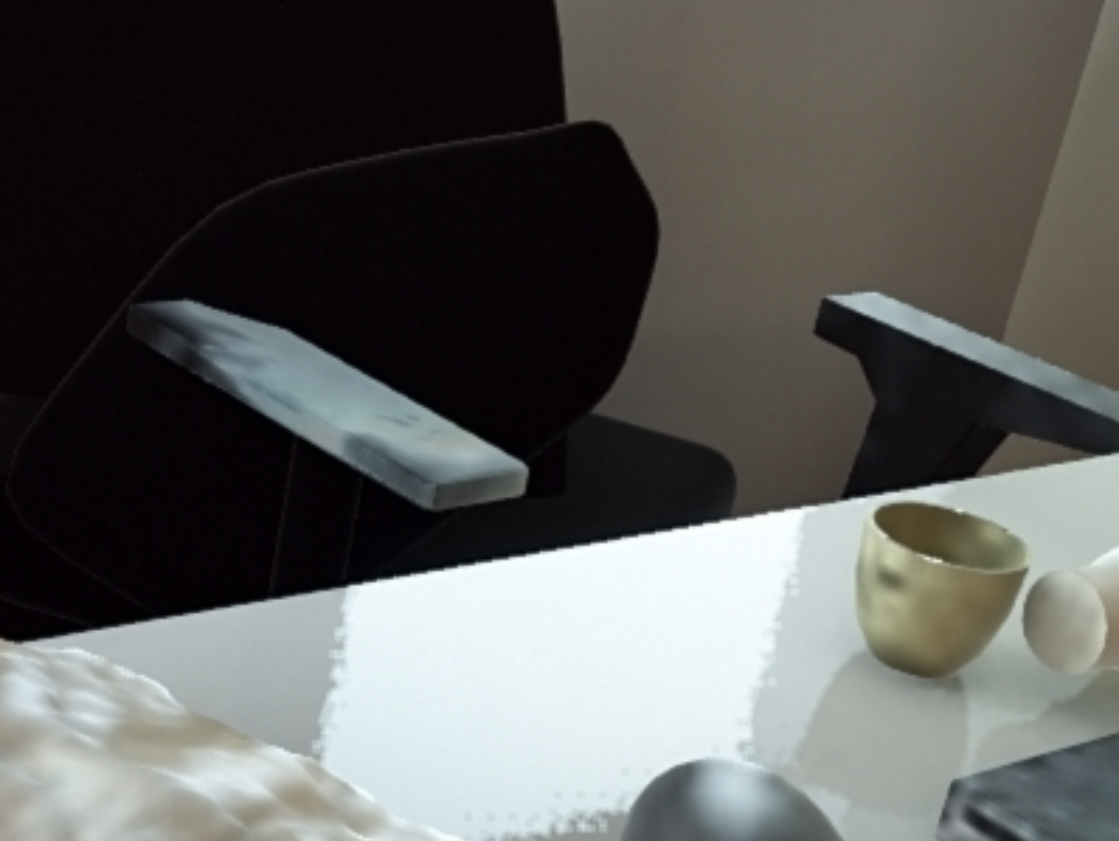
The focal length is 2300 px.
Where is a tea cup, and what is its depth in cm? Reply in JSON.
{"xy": [915, 594], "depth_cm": 70.7}
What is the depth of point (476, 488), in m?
1.144
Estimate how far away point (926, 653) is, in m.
0.718
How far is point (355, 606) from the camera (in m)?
0.684
